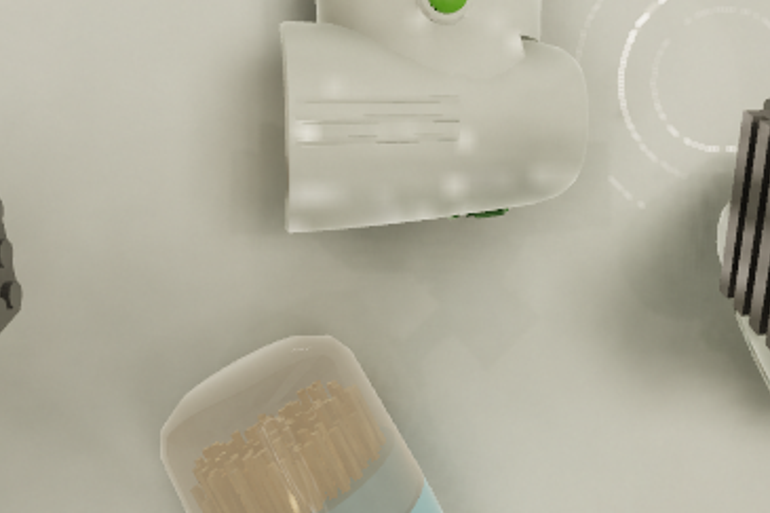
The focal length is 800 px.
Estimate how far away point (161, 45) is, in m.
0.174
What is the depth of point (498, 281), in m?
0.178
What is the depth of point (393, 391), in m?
0.181
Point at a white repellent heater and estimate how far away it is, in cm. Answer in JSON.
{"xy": [463, 102], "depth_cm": 12.9}
